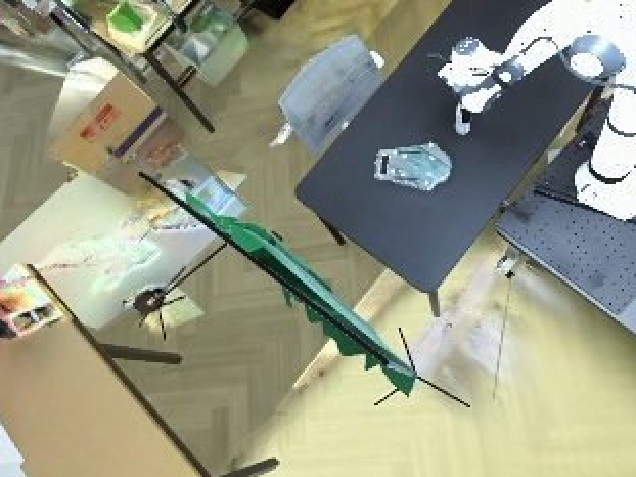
(1) What's the camera depth reading for the plate located at 422,164, in meters? Roughly is fine. Format: JSON
Solution: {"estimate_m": 1.8}
(2) what is distance of the spot at pixel 452,148 to the camera
Report lengths in meters. Roughly is fine. Format: JSON
Solution: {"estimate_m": 1.8}
(3) depth from camera for the spot at pixel 444,271
Report lengths in meters. Roughly is fine. Format: JSON
Solution: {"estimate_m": 1.6}
(4) Depth reading at the spot at pixel 407,201, in meters? Roughly is fine. Format: JSON
Solution: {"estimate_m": 1.8}
